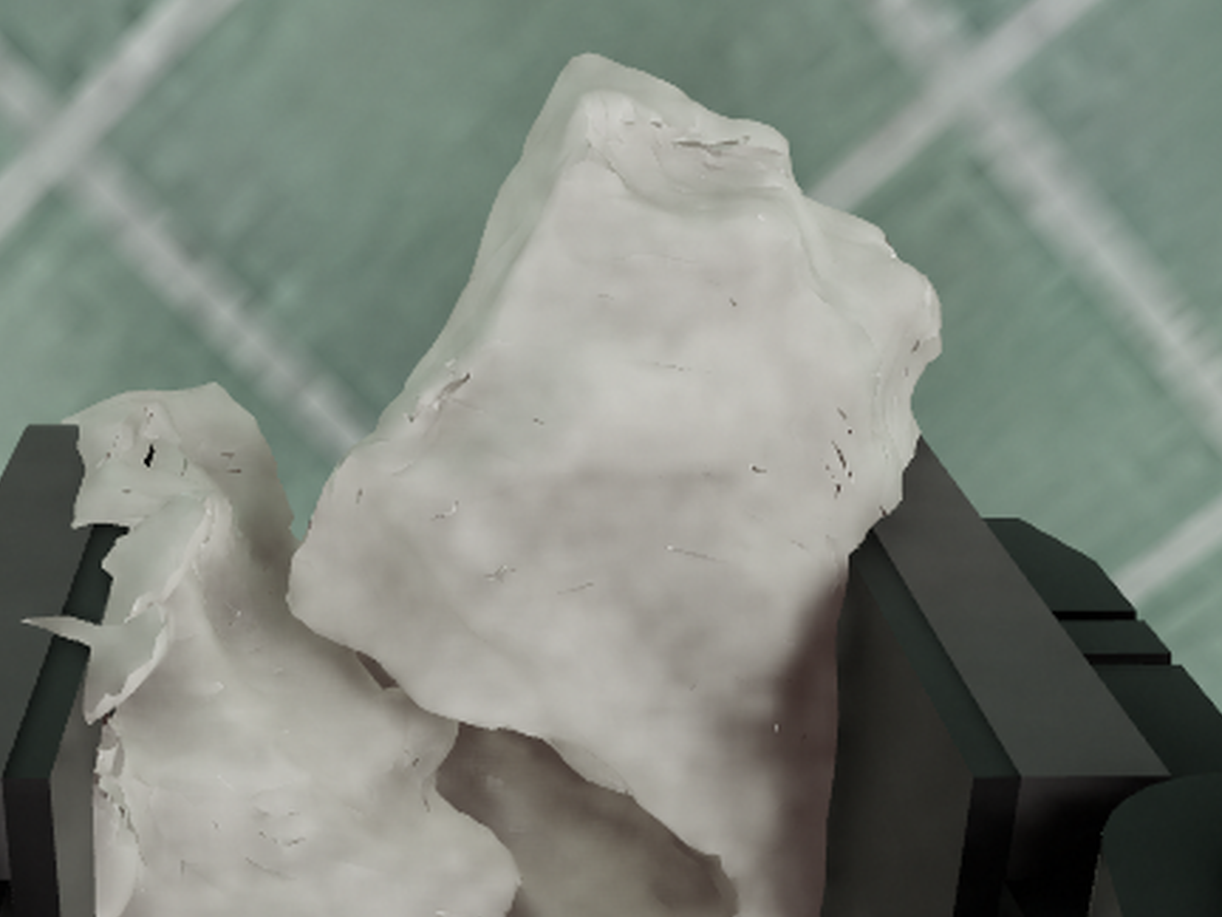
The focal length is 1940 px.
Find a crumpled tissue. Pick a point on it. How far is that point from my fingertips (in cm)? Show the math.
Where the fingertips would meet: pixel (468, 652), depth ≈ 9.7 cm
Crumpled tissue: pixel (567, 853), depth ≈ 8.8 cm
Ahead = object depth - fingertip depth = 8.8 - 9.7 = -0.9 cm
Right of the fingertips ≈ 0.4 cm
Down from the fingertips ≈ 0.9 cm
Straight-line distance = sqrt(ahead^2 + right^2 + down^2) = sqrt((-0.9)^2 + 0.4^2 + 0.9^2) = 1.3 cm
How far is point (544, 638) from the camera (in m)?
0.079
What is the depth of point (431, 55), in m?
0.129
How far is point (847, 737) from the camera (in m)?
0.081
